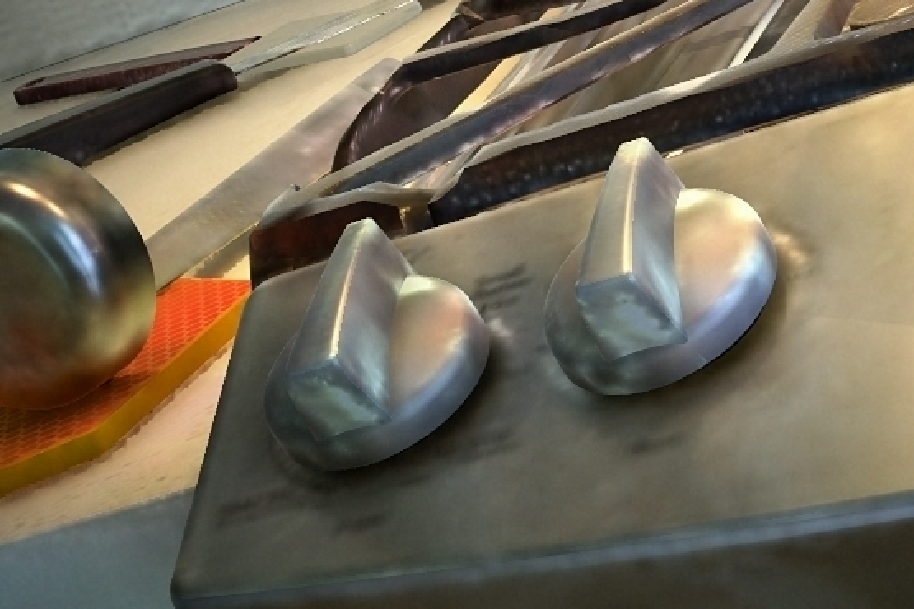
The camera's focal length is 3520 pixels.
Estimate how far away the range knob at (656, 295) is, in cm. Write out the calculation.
Actual size ≈ 5.2 cm
Opposite edges: (608, 394), (710, 189)
Size in pixels = √((710 − 608)² + (394 − 189)²) = 229 px
Depth = focal length × actual size / size in pixels = 3520 × 5.2 / 229 = 79.9 cm
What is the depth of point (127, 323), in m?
0.90
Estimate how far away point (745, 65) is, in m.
0.82
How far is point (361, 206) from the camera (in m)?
0.84
